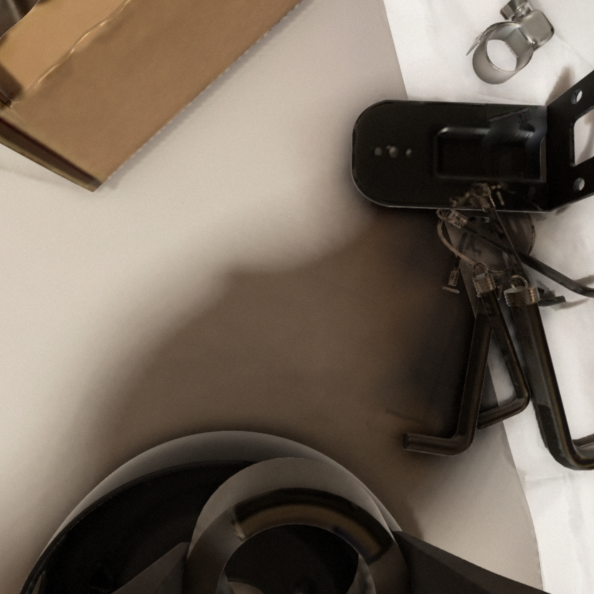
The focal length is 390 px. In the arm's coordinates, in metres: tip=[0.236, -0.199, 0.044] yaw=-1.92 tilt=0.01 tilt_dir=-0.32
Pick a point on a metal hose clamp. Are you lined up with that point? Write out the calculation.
Metal hose clamp: pixel (523, 32)
Going straight down, the gripper lands at: (278, 462)
Gap right in the image ~ 0.090 m
Gap up in the image ~ 0.167 m
Image right, in the arm's axes = (cos(yaw), sin(yaw)) = (cos(-1.92), sin(-1.92)) = (-0.342, -0.940)
Image up, in the arm's axes = (-sin(yaw), cos(yaw)) = (0.940, -0.342)
Move = gap right * image right + gap up * image up = 0.090 * (-0.342, -0.940) + 0.167 * (0.940, -0.342) = (0.126, -0.142) m
New position = tip + move = (0.236, -0.199) + (0.126, -0.142) = (0.362, -0.341) m
Length of the move = sqrt(0.126**2 + (-0.142)**2) = 0.190 m
Lined up (within 0.02 m)? 0.190 >= 0.02, so no
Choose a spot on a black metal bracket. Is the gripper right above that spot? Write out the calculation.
Black metal bracket: pixel (430, 167)
Going straight down, the gripper lands at: (278, 462)
Gap right in the image ~ 0.058 m
Gap up in the image ~ 0.117 m
Image right, in the arm's axes = (cos(yaw), sin(yaw)) = (cos(-1.92), sin(-1.92)) = (-0.342, -0.940)
Image up, in the arm's axes = (-sin(yaw), cos(yaw)) = (0.940, -0.342)
Move = gap right * image right + gap up * image up = 0.058 * (-0.342, -0.940) + 0.117 * (0.940, -0.342) = (0.090, -0.095) m
New position = tip + move = (0.236, -0.199) + (0.090, -0.095) = (0.326, -0.294) m
Length of the move = sqrt(0.090**2 + (-0.095)**2) = 0.131 m
Lined up (within 0.02 m)? 0.131 >= 0.02, so no
